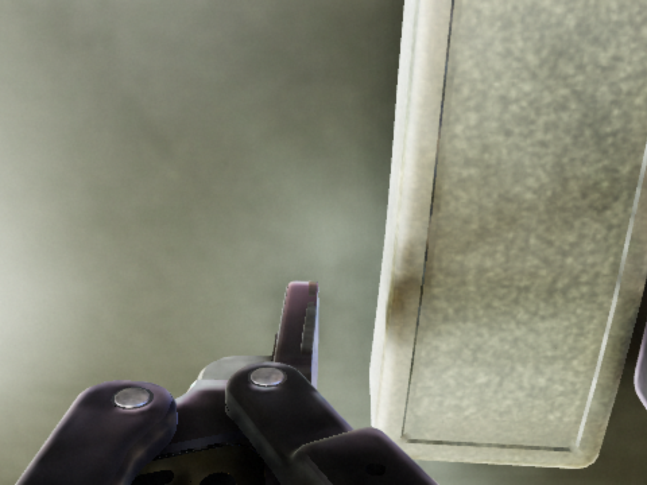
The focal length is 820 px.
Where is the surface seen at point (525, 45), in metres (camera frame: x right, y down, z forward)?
(0.034, -0.034, 0.140)

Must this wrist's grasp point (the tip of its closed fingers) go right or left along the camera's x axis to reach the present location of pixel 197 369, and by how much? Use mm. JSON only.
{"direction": "left", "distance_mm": 64}

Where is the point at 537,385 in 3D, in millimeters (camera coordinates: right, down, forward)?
(44, 30, 171)

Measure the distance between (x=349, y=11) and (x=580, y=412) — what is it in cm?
9.7

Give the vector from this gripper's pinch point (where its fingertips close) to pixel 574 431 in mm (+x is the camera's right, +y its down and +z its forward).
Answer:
(22, 25, 4)

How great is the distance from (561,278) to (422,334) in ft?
0.097

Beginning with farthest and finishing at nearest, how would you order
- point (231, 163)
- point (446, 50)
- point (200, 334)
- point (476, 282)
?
point (200, 334) > point (231, 163) > point (476, 282) > point (446, 50)

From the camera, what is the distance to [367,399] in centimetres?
21.3

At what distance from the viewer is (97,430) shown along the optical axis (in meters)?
0.106

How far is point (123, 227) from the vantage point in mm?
193

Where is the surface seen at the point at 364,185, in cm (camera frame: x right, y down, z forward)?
(0.9, -1.3, 18.6)

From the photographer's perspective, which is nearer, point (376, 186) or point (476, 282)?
point (476, 282)

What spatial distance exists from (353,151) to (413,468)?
3.90 inches

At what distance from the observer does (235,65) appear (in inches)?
6.88

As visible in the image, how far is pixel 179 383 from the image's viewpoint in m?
0.214

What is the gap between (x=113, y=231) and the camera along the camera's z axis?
0.637ft

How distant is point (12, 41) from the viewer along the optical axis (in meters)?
0.174

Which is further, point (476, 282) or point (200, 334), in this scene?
point (200, 334)

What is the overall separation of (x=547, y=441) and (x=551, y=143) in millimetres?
68

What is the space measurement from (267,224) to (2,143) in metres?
0.062

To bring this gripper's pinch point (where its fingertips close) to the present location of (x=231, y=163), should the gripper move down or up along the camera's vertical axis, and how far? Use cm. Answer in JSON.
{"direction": "up", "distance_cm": 3.3}

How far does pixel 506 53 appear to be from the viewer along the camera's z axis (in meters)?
0.140

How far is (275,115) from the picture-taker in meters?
0.179

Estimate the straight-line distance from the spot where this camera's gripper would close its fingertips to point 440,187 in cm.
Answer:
3.4

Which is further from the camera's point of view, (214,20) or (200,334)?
(200,334)

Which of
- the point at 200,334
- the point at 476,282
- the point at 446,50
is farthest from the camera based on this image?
the point at 200,334
